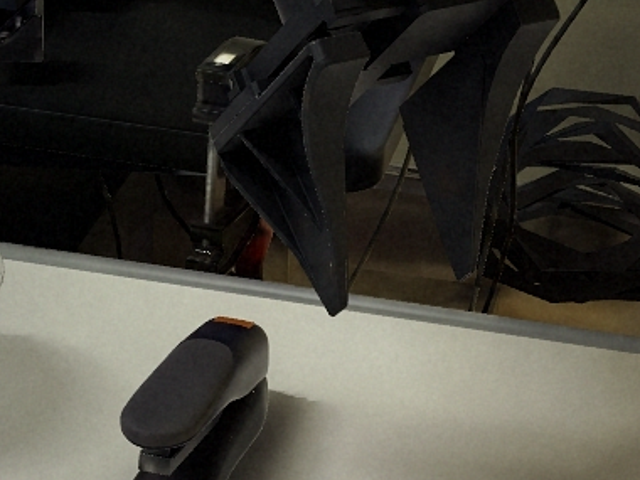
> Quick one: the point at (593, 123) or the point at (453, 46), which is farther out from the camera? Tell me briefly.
The point at (593, 123) sits farther back.
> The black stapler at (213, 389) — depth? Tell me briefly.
The depth is 85.7 cm.
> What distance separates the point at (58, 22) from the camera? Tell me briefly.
Somewhere near 124.7 cm.
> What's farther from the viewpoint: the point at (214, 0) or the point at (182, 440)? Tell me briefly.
Probably the point at (214, 0).
